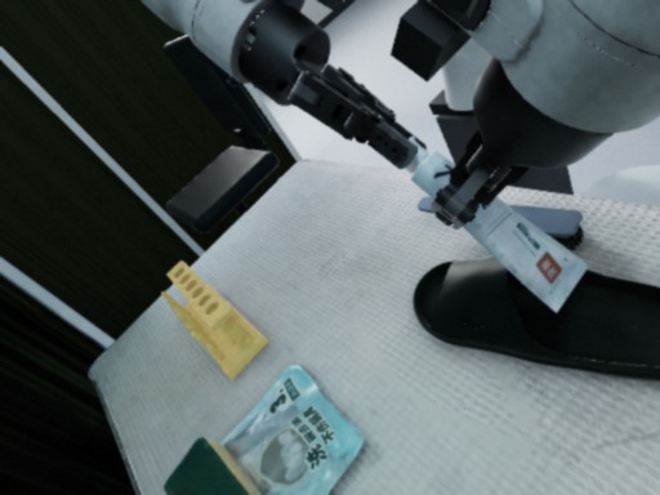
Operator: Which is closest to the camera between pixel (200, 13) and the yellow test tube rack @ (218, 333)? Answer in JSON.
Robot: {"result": "pixel (200, 13)"}
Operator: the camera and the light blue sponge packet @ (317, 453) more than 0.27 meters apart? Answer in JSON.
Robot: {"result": true}
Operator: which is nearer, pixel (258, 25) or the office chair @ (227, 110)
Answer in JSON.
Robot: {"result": "pixel (258, 25)"}
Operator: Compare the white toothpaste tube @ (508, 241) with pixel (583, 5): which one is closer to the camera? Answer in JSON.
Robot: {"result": "pixel (583, 5)"}
